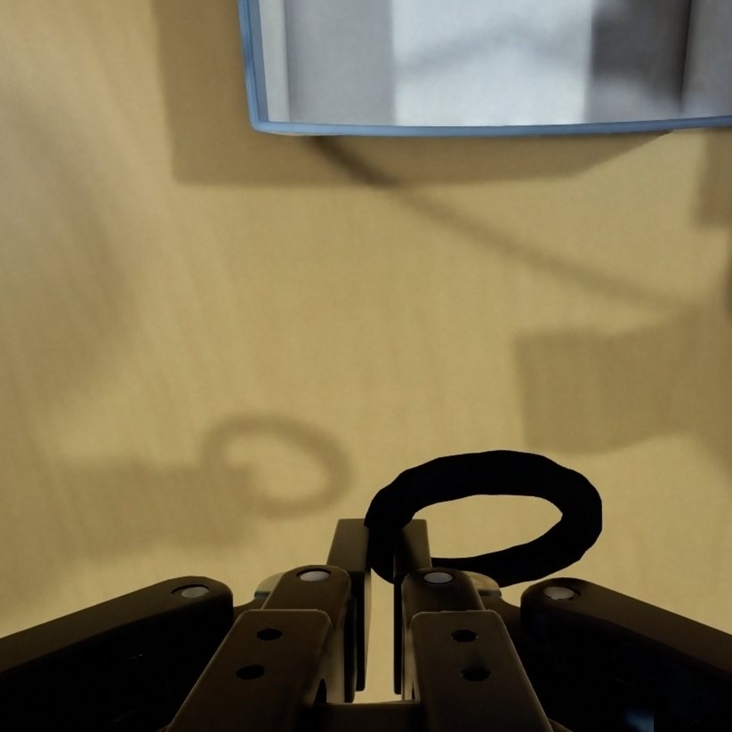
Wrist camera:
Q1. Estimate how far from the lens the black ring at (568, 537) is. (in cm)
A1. approximately 14.6 centimeters

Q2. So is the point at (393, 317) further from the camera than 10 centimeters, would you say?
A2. yes

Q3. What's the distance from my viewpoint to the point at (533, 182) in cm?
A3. approximately 22.2 centimeters

